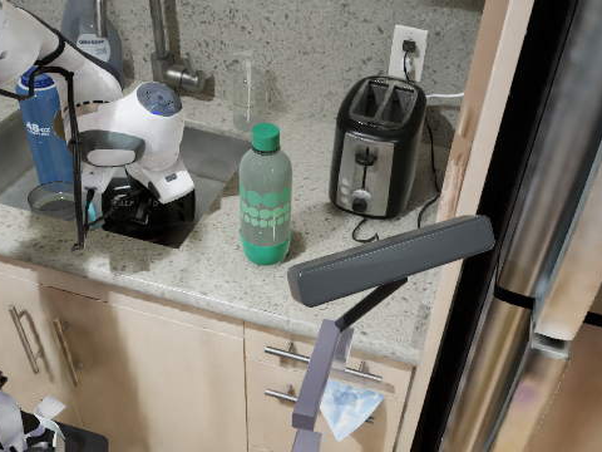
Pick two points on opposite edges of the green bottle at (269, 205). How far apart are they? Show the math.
Actual size ≈ 8.2 cm
Endpoints: (239, 205), (290, 205)
Apparent size = 290 − 239 = 51 px
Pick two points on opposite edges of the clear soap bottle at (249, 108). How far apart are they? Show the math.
Actual size ≈ 13.4 cm
Endpoints: (249, 71), (249, 131)
Apparent size = 131 − 71 = 60 px
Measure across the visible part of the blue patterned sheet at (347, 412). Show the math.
Actual size ≈ 9.1 cm
Endpoints: (341, 439), (355, 386)
Apparent size = √((355 − 341)² + (439 − 386)²) = 55 px
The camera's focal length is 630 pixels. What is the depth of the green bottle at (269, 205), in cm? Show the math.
Distance = focal length × actual size ÷ apparent size = 630 × 8.2 ÷ 51 = 101.3 cm
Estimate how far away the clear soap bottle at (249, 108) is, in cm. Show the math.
Distance = focal length × actual size ÷ apparent size = 630 × 13.4 ÷ 60 = 140.7 cm
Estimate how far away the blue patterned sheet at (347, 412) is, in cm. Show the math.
Distance = focal length × actual size ÷ apparent size = 630 × 9.1 ÷ 55 = 104.2 cm
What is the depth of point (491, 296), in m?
0.684
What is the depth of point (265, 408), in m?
1.226
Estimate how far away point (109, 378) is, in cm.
130.2
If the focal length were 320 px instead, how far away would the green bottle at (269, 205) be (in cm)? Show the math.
Distance = focal length × actual size ÷ apparent size = 320 × 8.2 ÷ 51 = 51.5 cm
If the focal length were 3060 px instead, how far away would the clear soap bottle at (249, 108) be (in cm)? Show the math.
Distance = focal length × actual size ÷ apparent size = 3060 × 13.4 ÷ 60 = 683.4 cm
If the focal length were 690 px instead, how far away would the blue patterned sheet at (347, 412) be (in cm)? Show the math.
Distance = focal length × actual size ÷ apparent size = 690 × 9.1 ÷ 55 = 114.2 cm
